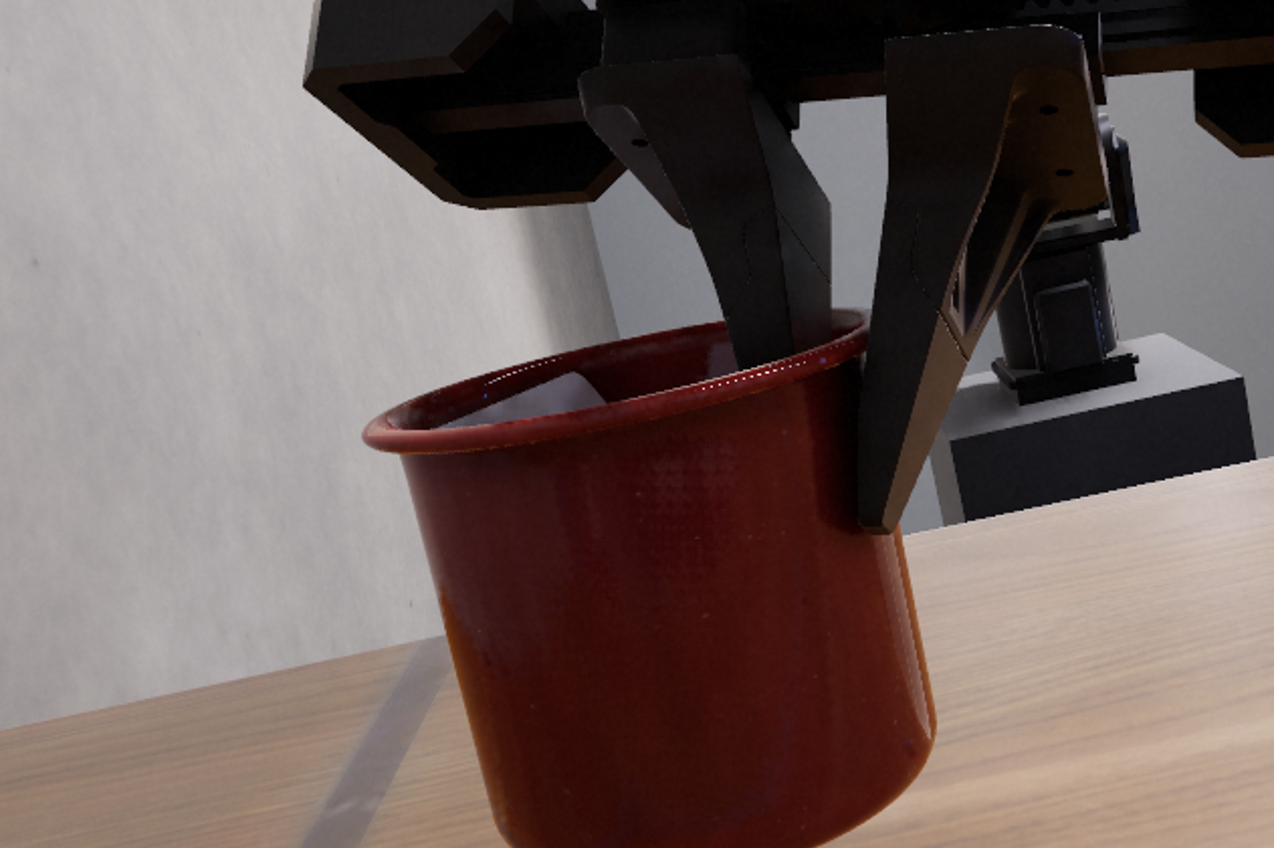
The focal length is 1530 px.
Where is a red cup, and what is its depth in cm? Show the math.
Location: (705, 717)
Edge pixels: (450, 652), (906, 561)
Size in the image = sqrt((906 - 450)**2 + (652 - 561)**2) = 465 px
Physical size ~ 7.7 cm
Depth = focal length * physical size / size in the image = 1530 * 7.7 / 465 = 25.3 cm
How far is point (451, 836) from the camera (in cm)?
40.6
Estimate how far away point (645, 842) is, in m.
0.24
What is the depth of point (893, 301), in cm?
24.0
